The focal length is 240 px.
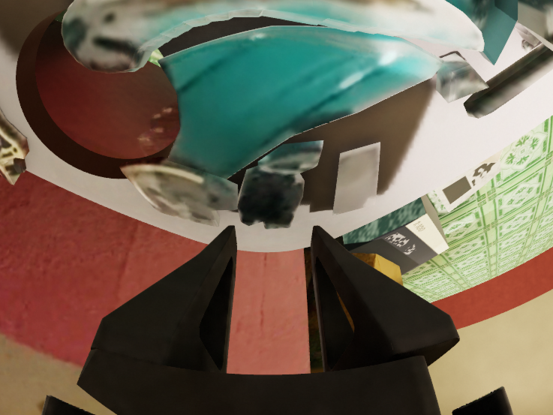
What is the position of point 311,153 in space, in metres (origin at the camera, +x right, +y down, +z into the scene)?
(0.013, -0.020, 0.089)

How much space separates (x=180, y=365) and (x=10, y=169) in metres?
0.145

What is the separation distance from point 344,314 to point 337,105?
79 mm

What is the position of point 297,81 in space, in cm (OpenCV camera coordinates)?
(0.6, -3.7, 6.5)

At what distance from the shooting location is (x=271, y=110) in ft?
0.243

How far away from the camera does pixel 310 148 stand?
0.290 feet

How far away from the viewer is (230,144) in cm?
8.5

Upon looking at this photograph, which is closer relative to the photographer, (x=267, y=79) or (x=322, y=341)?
(x=267, y=79)

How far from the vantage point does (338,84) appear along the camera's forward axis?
66mm

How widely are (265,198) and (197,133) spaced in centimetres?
4.1

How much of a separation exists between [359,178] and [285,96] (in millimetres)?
52

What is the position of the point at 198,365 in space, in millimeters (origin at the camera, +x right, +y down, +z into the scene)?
(-21, 42, 53)

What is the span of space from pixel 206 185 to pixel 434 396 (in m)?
0.104

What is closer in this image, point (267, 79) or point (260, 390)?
point (260, 390)

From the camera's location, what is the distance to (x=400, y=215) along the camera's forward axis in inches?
17.58

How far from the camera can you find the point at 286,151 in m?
0.089

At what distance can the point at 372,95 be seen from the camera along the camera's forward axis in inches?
2.68

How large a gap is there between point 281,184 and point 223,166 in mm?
24

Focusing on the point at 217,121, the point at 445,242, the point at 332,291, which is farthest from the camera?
the point at 445,242

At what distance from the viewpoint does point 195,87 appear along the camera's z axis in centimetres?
6.5

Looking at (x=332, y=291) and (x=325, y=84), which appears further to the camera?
(x=332, y=291)

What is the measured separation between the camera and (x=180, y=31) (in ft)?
0.160

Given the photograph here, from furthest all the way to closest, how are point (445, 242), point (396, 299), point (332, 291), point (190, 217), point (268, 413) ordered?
point (445, 242) > point (190, 217) > point (332, 291) > point (396, 299) > point (268, 413)
